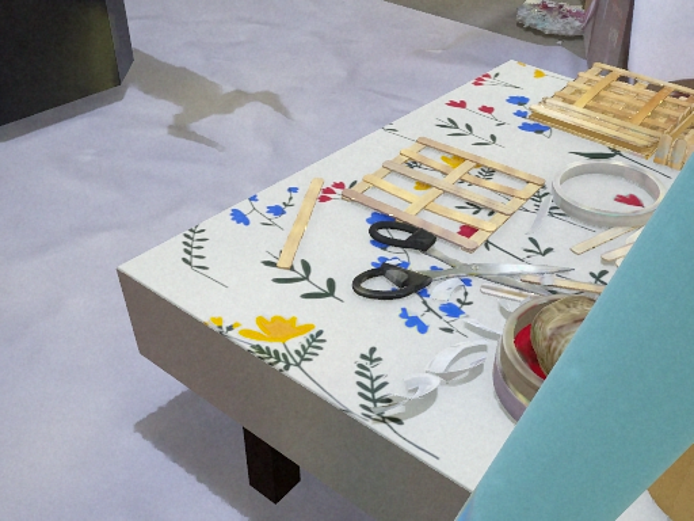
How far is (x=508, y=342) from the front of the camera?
398mm

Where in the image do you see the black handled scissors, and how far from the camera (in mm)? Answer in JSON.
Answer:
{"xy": [393, 272], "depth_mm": 492}

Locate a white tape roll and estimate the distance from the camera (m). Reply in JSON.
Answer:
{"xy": [660, 189], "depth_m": 0.561}

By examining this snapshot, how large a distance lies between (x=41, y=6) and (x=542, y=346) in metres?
0.834

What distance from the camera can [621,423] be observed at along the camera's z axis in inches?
7.27

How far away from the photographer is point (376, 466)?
416 mm

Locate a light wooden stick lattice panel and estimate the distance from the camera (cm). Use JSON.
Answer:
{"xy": [472, 221], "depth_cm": 54.4}

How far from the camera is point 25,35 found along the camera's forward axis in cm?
96.3

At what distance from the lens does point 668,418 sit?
0.582 ft

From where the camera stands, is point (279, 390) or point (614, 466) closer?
point (614, 466)

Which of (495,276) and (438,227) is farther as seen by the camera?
(438,227)

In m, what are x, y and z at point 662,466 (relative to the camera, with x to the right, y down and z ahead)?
(0.080, 0.052, 0.196)

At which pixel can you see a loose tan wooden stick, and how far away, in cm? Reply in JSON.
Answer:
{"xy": [292, 242], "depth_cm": 52.3}

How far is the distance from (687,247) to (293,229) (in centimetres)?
39.7

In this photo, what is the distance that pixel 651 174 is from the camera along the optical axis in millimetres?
579

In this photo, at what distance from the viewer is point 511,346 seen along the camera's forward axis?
396 millimetres

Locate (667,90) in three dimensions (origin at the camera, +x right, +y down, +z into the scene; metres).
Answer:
(0.290, -0.154, 0.695)

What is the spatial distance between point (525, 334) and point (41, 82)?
81.4cm

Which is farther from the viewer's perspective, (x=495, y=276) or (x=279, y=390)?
(x=495, y=276)

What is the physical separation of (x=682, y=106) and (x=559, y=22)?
71.5 cm

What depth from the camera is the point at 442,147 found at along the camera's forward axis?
626 mm
